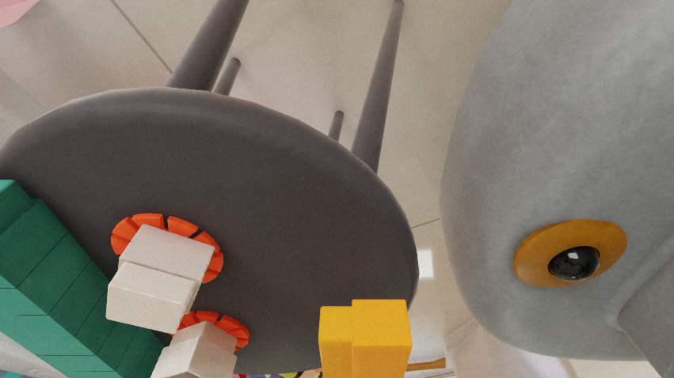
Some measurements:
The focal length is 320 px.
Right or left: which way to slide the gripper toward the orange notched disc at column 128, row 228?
left
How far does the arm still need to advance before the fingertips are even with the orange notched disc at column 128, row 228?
~1.4 cm
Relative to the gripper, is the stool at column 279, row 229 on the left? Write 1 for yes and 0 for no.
1
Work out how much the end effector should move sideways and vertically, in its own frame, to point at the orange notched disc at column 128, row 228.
left 6.9 cm; up 4.7 cm
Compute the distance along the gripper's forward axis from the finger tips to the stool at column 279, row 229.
~1.7 cm
